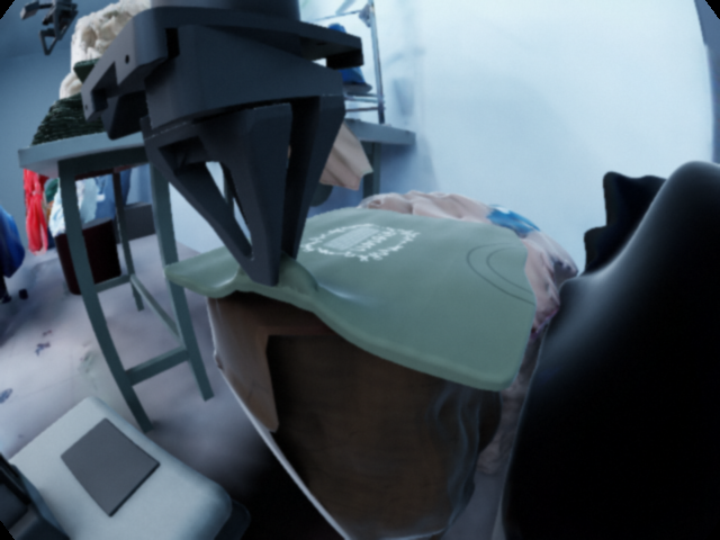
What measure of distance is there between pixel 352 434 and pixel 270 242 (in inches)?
7.31

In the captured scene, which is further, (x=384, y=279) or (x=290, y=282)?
(x=384, y=279)

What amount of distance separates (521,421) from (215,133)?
27.1 cm

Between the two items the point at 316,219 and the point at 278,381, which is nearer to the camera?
the point at 278,381

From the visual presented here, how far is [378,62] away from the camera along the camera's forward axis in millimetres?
680

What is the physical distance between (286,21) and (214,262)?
17.2 centimetres

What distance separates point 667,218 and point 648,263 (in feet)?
0.160

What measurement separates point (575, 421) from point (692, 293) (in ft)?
0.379

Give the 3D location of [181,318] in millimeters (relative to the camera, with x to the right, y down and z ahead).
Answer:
(-454, 124, 670)

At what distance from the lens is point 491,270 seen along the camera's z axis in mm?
199

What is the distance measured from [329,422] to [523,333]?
16.6cm

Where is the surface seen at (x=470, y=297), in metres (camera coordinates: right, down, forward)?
(0.060, 0.015, 0.157)

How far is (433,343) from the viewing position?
11.5cm

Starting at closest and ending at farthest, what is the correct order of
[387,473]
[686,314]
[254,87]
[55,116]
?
[254,87]
[686,314]
[387,473]
[55,116]

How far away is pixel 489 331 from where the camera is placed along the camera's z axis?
0.416 ft

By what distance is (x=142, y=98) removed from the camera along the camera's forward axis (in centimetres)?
10.9

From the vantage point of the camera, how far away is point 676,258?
132 millimetres

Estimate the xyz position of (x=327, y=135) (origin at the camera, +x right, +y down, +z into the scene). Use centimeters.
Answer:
(-1.2, -5.0, 10.4)

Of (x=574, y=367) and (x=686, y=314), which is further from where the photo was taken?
(x=574, y=367)

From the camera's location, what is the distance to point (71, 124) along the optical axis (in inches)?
12.26

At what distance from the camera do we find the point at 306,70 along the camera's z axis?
84 millimetres

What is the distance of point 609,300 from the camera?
0.221 m

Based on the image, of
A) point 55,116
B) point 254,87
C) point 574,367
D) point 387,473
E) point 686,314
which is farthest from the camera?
point 55,116
